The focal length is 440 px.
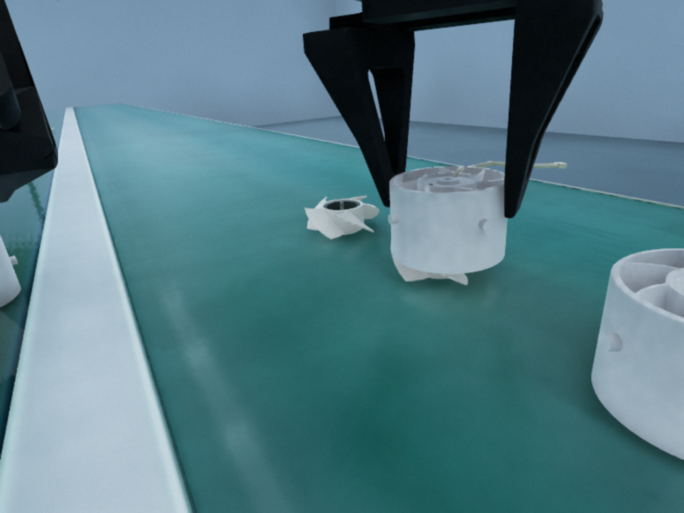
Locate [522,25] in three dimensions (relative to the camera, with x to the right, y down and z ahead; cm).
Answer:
(5.2, -6.7, 12.7)

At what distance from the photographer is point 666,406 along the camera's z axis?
0.099m

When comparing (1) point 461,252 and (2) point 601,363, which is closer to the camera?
(2) point 601,363

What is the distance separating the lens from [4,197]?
0.571ft

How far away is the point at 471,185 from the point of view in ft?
0.582

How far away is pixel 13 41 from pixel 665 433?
0.208 metres

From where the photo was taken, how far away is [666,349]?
0.095 meters

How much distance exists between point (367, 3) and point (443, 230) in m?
0.084

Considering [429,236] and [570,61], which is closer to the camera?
[570,61]

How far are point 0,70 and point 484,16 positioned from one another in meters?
0.162

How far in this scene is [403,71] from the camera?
0.199 metres

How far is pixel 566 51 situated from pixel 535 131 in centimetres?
2.7

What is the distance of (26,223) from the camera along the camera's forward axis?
1.133 ft

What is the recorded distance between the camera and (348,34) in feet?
0.510

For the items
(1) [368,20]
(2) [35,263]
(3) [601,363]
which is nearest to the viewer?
(3) [601,363]

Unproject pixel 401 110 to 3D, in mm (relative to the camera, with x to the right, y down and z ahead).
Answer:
(27, -67, 200)

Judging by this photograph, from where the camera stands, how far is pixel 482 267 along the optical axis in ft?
0.584
